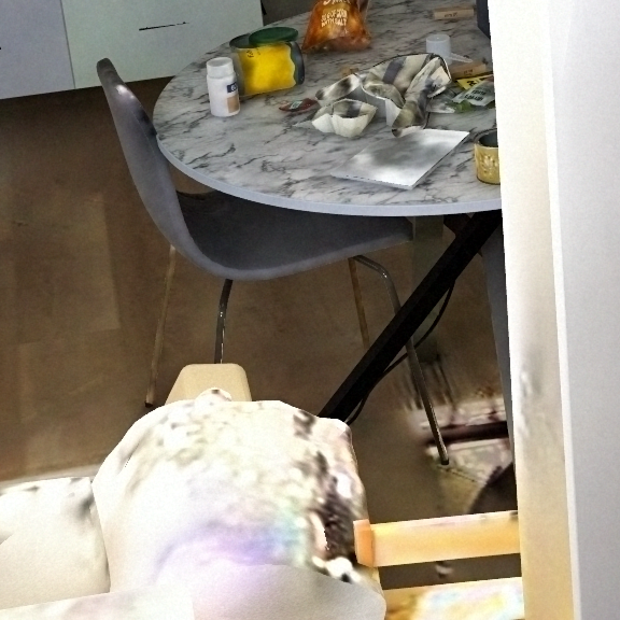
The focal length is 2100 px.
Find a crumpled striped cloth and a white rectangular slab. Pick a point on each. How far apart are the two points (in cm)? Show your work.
Crumpled striped cloth: at (347, 103), depth ≈ 355.5 cm
White rectangular slab: at (409, 167), depth ≈ 334.0 cm
Gap across the image ≈ 15.4 cm
Depth gap = 355.5 - 334.0 = 21.5 cm
Total distance = √(gap across the image² + depth gap²) = √(15.4² + 21.5²) = 26.4 cm
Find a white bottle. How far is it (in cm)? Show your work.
Position in the image: (220, 103)
Opposite edges: (221, 76), (226, 117)
Apparent span = √((226 - 221)² + (117 - 76)²) = 41 px
Actual span ≈ 7.4 cm
Depth = focal length · actual span / apparent span = 2100 · 7.4 / 41 = 379.0 cm
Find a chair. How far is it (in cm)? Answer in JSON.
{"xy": [213, 242], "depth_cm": 389.9}
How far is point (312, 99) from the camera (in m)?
3.679
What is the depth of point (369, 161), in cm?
337.7
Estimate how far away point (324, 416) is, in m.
3.904
